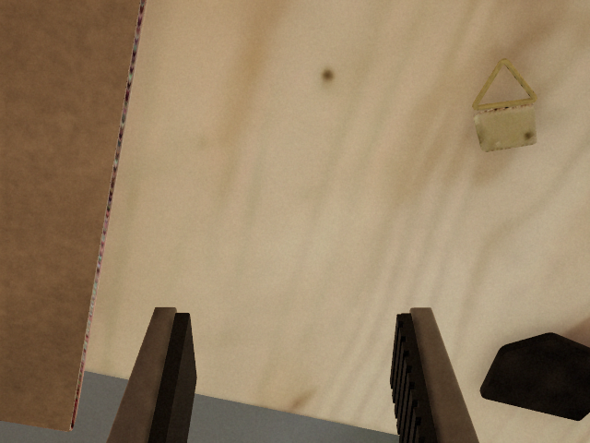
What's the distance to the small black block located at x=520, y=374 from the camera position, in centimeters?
25.1 centimetres
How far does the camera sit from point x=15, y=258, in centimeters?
18.0 centimetres
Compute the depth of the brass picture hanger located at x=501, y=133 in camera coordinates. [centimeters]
20.0 centimetres
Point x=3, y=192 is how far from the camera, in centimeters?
16.9 centimetres
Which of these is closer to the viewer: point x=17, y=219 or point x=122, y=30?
point x=122, y=30
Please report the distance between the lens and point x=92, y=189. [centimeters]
16.9 centimetres
